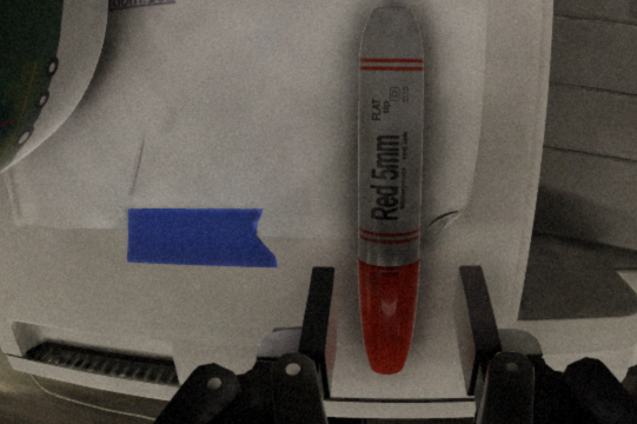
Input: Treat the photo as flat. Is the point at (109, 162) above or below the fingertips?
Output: Above.
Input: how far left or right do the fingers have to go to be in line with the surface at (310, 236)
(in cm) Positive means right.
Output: -3.2
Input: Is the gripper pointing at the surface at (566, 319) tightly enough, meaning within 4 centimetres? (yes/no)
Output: No.
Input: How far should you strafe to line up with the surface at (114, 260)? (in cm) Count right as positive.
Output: -12.0
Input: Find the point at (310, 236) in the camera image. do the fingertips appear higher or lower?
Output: Lower.
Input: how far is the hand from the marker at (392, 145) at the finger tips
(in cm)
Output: 4.6
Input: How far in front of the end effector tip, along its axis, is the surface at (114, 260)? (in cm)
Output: 2.2
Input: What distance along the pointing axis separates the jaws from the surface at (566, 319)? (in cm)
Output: 2.3
